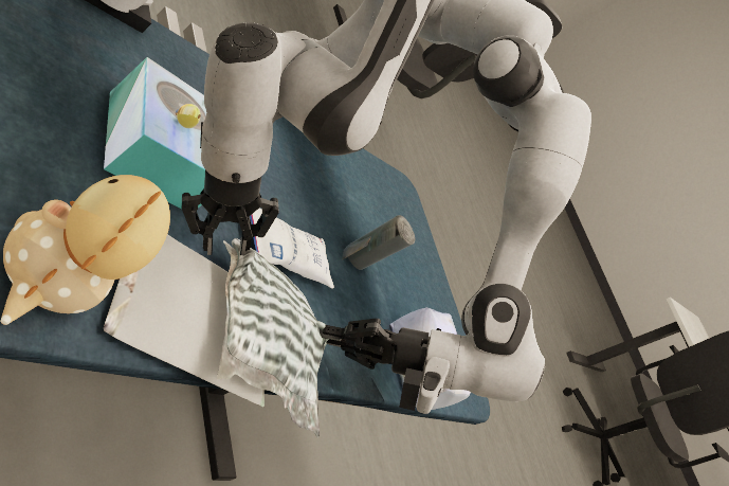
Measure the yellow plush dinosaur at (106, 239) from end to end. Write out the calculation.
Actual size ≈ 19.4 cm
Edge pixels: (9, 279), (170, 214)
Size in the image = √((170 − 9)² + (279 − 214)²) = 174 px
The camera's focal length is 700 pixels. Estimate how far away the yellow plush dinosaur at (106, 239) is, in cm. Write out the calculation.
Distance from the camera = focal length × actual size / size in the image = 700 × 19.4 / 174 = 78.0 cm
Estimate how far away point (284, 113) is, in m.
0.86
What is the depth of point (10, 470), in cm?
149.1
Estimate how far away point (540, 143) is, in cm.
108.1
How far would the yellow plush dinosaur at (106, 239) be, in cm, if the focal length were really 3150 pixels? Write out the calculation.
Distance from the camera = focal length × actual size / size in the image = 3150 × 19.4 / 174 = 351.2 cm
